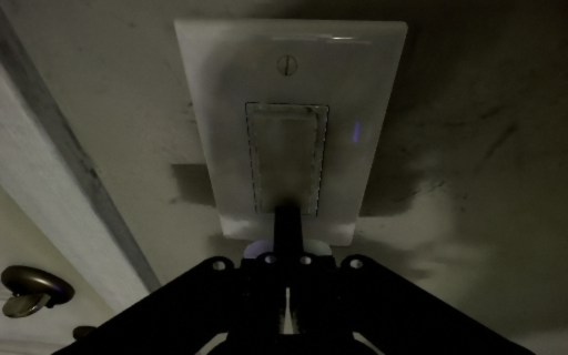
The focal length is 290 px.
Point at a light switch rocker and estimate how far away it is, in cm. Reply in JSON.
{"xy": [281, 168], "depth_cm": 13.2}
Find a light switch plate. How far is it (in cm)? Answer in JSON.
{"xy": [315, 62], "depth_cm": 10.1}
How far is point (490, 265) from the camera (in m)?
0.182
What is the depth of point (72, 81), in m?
0.122
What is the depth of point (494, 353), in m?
0.072
